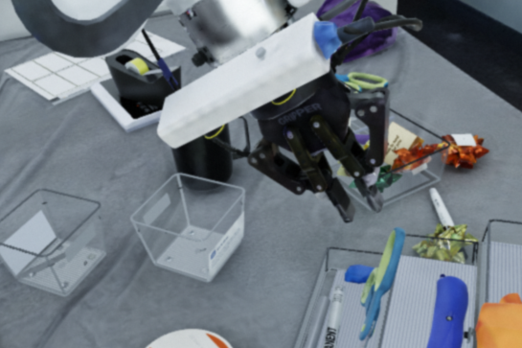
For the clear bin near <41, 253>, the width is 5.2 in.
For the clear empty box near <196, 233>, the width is 5.0 in.
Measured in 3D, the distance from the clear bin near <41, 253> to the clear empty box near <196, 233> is 7.7 in.
